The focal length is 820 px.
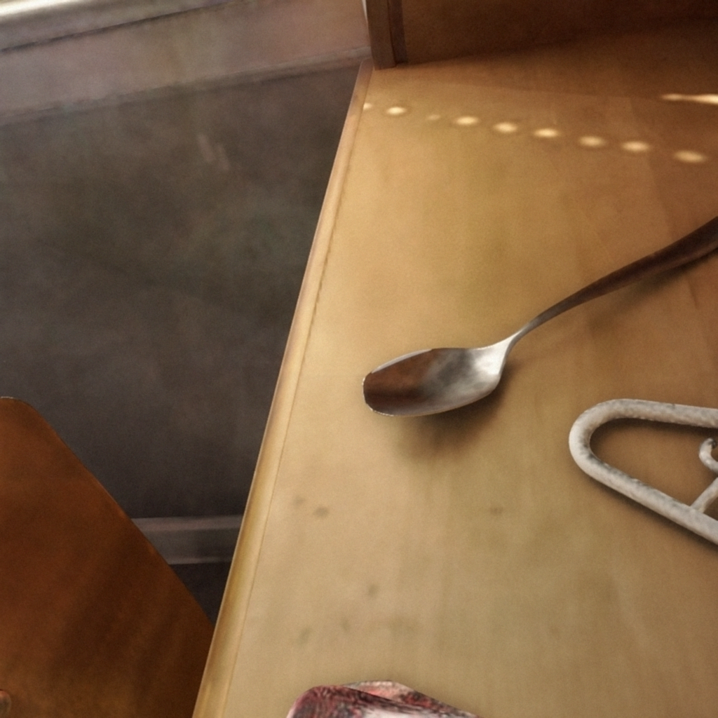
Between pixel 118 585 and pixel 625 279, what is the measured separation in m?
0.275

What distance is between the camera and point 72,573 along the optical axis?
0.368m

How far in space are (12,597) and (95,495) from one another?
57mm

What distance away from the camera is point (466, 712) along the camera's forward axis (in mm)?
242

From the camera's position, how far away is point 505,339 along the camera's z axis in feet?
1.182

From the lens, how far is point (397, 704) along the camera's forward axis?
23.4 cm

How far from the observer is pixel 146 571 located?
1.312 ft

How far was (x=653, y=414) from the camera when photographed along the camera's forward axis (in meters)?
0.314

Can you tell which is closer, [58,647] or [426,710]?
[426,710]

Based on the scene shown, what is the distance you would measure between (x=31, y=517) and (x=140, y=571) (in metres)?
0.065

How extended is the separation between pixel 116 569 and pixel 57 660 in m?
0.047

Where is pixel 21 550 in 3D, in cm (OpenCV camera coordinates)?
(-14.4, 8.2, 34.9)

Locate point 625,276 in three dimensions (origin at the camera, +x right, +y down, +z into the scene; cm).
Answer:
(12.2, -3.8, 37.4)

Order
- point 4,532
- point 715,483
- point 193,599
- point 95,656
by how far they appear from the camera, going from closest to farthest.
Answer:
point 715,483 → point 4,532 → point 95,656 → point 193,599

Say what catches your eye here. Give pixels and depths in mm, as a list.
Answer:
- white clothes hanger (584,456): 303 mm
- steel spoon (435,370): 359 mm

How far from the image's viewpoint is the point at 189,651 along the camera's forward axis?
419 mm

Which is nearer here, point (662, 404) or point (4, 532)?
point (662, 404)

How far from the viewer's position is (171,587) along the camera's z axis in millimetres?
412
